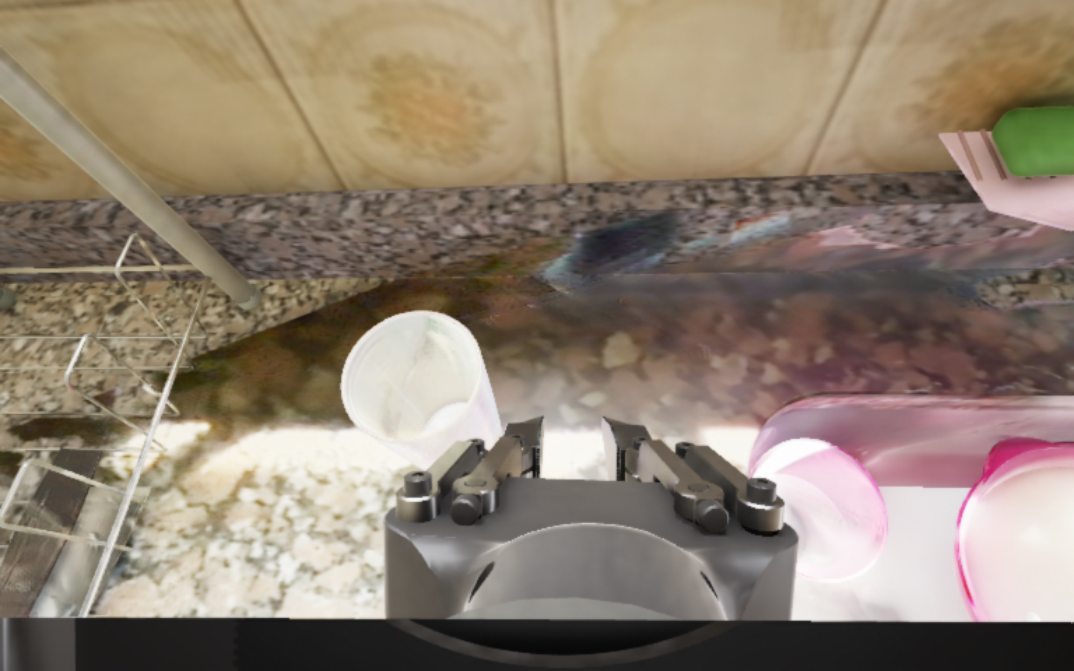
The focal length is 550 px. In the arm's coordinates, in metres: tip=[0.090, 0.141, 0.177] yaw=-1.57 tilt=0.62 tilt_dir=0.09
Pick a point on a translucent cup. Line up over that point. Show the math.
Translucent cup: pixel (417, 386)
Where the gripper would land: (580, 483)
Error right in the picture ~ -0.097 m
Error up in the picture ~ 0.048 m
Picture right, in the arm's axes = (cos(yaw), sin(yaw)) = (cos(-1.57), sin(-1.57)) = (0.001, -1.000)
Picture up, in the arm's axes = (-sin(yaw), cos(yaw)) = (1.000, 0.001)
Move = error right * picture right + error up * picture up = -0.097 * (0.001, -1.000) + 0.048 * (1.000, 0.001) = (0.048, 0.097) m
Target = tip + move = (0.090, 0.141) + (0.048, 0.097) = (0.138, 0.238) m
Distance to move = sqrt(0.048**2 + 0.097**2) = 0.108 m
Lined up before moving (within 0.02 m)? 0.108 >= 0.02, so no
